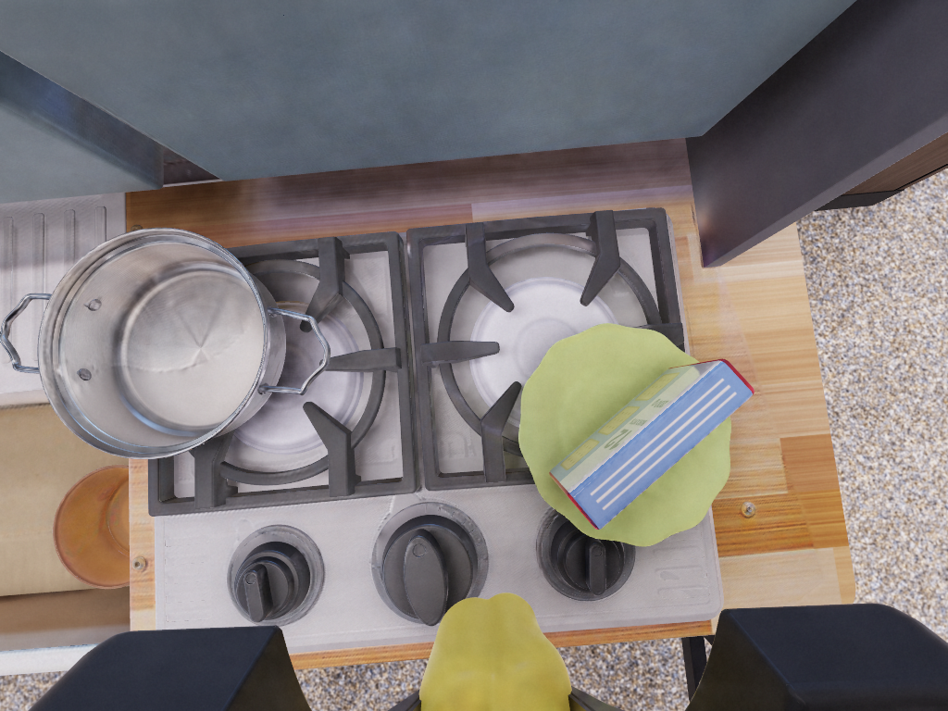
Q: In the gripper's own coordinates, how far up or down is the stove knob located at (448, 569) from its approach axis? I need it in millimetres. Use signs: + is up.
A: -10
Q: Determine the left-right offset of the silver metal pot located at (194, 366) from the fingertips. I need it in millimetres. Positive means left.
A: 142
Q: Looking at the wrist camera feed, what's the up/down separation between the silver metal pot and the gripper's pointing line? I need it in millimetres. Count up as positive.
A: 85
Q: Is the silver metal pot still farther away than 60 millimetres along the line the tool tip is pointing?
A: yes
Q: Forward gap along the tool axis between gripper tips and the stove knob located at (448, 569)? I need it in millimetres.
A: 71
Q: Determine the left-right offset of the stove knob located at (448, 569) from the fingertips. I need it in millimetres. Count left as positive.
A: 17
